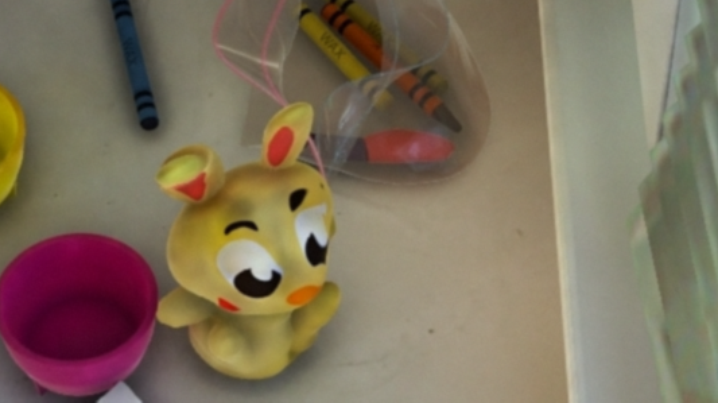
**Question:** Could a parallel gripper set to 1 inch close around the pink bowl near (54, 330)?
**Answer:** No

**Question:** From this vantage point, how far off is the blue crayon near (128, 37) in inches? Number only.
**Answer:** 39.2

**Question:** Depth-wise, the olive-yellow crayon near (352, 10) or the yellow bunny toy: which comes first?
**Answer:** yellow bunny toy

